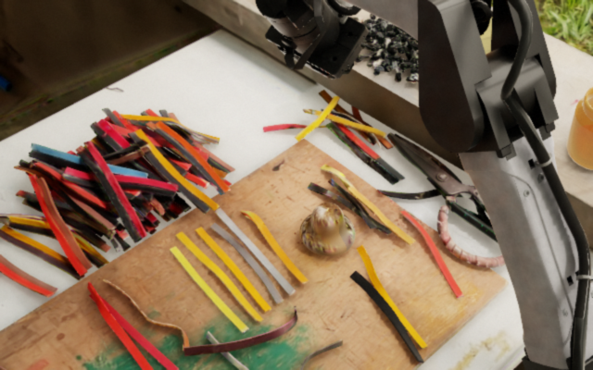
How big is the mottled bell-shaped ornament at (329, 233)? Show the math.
True size ~ 5.8 cm
Opposite edges: (310, 214), (347, 251)
Size in the image = sqrt((347 - 310)**2 + (251 - 214)**2) = 52 px
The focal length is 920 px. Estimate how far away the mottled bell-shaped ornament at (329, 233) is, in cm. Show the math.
Distance from the camera = focal length * true size / size in the image = 920 * 5.8 / 52 = 102.6 cm
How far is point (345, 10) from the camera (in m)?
0.97
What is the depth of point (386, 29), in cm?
119.9
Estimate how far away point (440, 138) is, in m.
0.73
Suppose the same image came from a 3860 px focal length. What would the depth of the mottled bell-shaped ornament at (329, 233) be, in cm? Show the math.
Distance from the camera = focal length * true size / size in the image = 3860 * 5.8 / 52 = 430.5 cm
